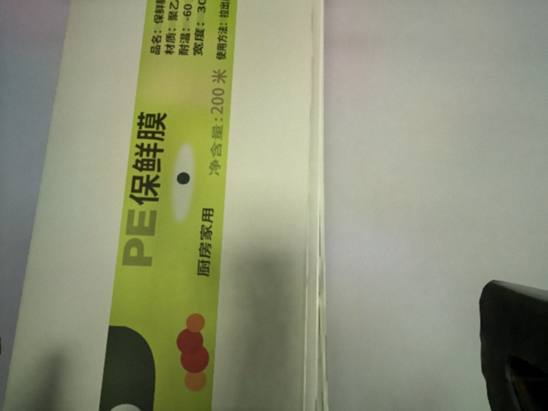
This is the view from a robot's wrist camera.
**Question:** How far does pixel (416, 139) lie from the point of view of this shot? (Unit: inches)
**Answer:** Around 10.3 inches.

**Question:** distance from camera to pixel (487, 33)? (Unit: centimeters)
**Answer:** Around 27.8 centimeters.

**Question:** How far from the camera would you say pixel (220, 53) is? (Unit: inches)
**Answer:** Around 7.0 inches.

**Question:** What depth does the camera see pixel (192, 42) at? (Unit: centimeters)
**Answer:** Around 18.0 centimeters.

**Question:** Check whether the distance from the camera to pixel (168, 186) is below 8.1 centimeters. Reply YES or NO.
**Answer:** NO.

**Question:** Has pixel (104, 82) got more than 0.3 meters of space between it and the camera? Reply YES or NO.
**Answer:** NO.

